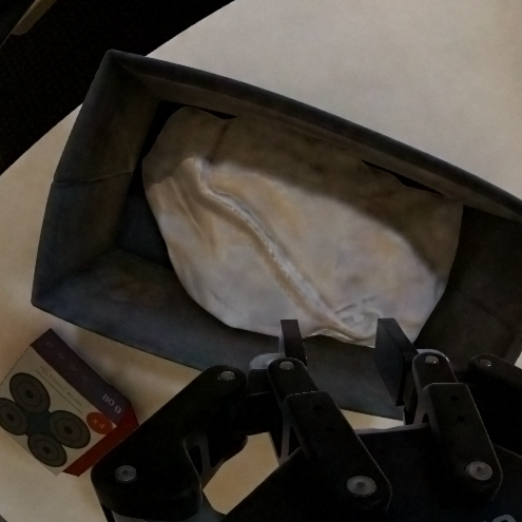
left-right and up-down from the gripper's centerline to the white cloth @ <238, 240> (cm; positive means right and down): -4.9, -2.2
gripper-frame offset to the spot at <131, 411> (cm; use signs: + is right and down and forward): -15.9, 15.7, 14.7
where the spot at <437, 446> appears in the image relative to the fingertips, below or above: below
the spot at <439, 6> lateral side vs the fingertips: right
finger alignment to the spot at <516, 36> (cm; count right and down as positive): 20.7, -20.7
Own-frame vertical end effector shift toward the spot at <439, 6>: up
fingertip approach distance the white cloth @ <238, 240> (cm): 10.4
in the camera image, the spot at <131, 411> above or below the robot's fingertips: below
